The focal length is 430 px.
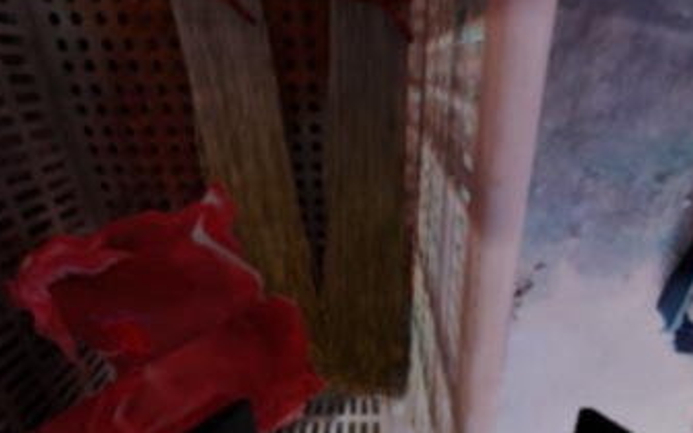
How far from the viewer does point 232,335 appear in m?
0.403

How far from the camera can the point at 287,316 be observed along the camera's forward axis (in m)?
0.435

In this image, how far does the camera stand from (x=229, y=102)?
16.83 inches

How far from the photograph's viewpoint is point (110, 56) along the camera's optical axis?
48.8 cm

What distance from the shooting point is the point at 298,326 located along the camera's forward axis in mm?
438

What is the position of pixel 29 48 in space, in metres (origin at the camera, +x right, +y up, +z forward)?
(-0.302, 0.153, 0.479)

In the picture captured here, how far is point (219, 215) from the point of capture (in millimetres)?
453

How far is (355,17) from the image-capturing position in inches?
15.60

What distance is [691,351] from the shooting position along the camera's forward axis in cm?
102.9

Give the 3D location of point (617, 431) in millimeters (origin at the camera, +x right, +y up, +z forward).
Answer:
(59, -47, 81)

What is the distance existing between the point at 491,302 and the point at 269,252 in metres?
0.321

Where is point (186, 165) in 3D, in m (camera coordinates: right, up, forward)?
(-0.176, 0.049, 0.517)

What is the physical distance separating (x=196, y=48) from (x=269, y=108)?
0.075 m

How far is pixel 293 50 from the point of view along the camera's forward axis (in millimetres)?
474
